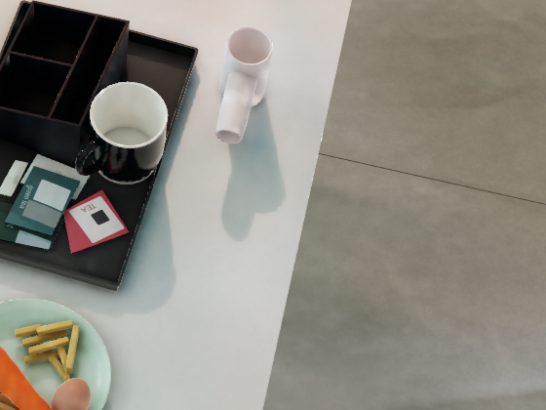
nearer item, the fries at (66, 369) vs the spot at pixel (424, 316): the fries at (66, 369)
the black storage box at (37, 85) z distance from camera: 2.31 m
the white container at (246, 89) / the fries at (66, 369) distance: 0.42 m
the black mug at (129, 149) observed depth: 2.18 m
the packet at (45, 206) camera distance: 2.23 m
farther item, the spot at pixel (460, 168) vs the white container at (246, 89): the spot at pixel (460, 168)
